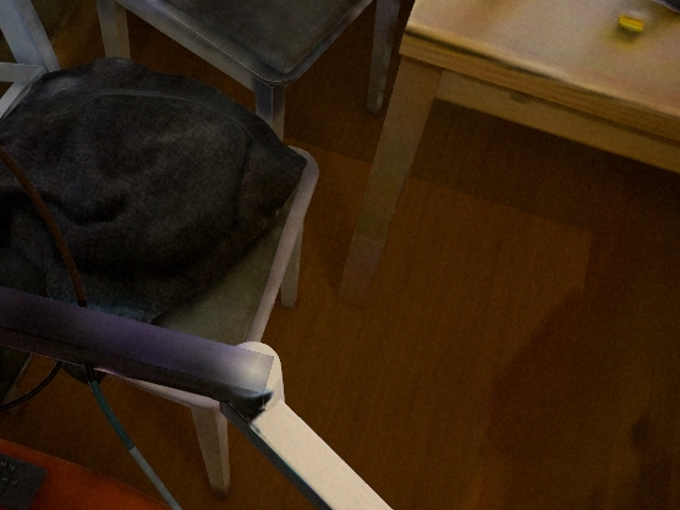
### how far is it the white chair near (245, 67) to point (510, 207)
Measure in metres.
0.73 meters

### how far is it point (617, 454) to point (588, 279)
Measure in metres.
0.36 meters

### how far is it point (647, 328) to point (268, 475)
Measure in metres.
0.81 meters

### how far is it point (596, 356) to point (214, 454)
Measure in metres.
0.82 meters

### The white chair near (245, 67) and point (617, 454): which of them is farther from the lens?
point (617, 454)

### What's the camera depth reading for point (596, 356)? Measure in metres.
1.85 meters

